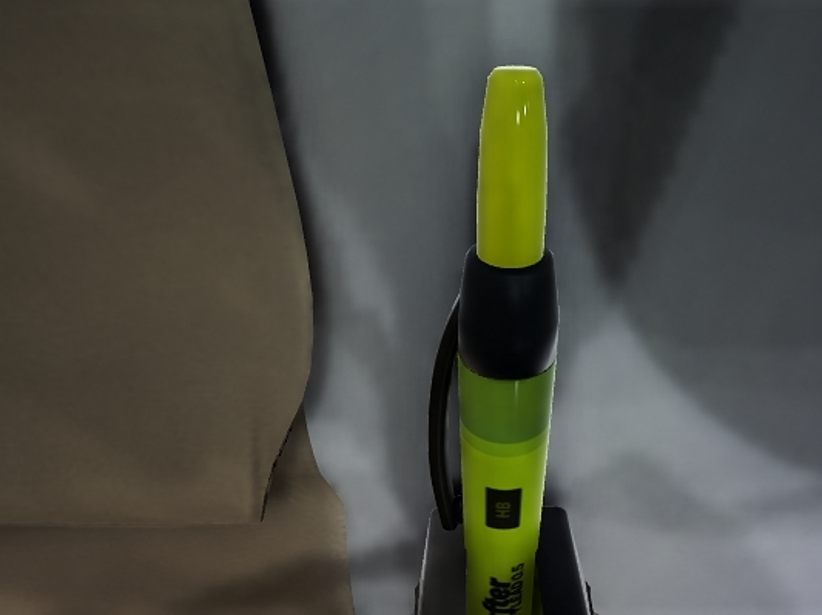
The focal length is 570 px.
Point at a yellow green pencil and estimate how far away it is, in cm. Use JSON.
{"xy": [497, 512], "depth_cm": 8.2}
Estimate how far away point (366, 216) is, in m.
0.080
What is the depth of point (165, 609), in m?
0.113
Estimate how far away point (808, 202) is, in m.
0.079
